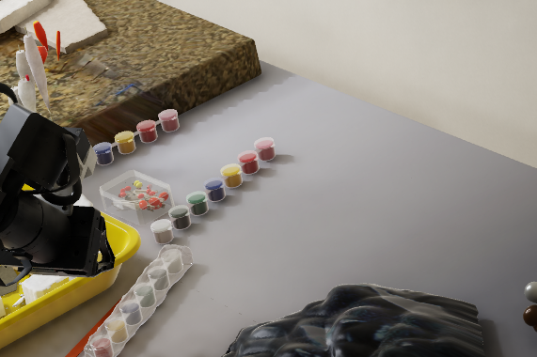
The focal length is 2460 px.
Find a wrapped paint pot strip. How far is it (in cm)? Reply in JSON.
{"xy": [118, 333], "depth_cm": 249.6}
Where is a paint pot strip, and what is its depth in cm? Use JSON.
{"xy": [201, 208], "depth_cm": 271.4}
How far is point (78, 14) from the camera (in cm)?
312.9
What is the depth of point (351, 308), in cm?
240.5
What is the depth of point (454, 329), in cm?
235.3
